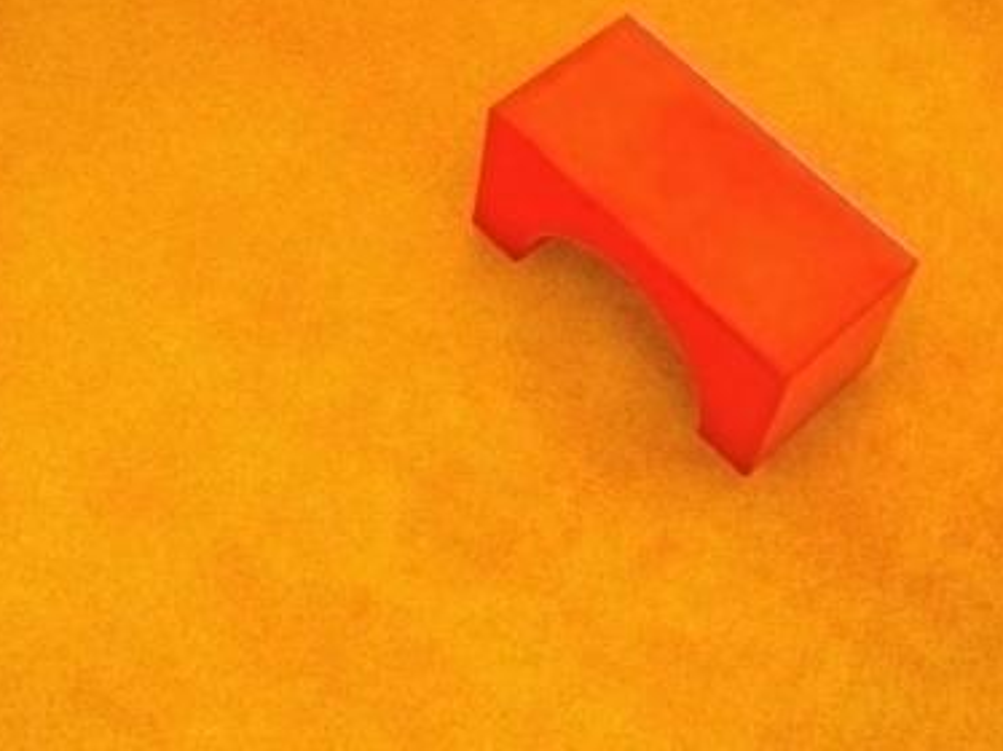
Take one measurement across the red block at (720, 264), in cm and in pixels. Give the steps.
True size: about 6.3 cm
Opposite edges: (525, 82), (847, 383)
Size in pixels = sqrt((847 - 525)^2 + (383 - 82)^2) = 441 px
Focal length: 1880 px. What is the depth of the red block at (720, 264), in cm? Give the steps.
Depth = focal length * true size / size in pixels = 1880 * 6.3 / 441 = 26.9 cm
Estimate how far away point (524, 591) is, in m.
0.25
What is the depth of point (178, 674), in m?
0.24
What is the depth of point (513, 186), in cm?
27.1
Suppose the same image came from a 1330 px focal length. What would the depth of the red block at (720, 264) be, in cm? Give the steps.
Depth = focal length * true size / size in pixels = 1330 * 6.3 / 441 = 19.0 cm
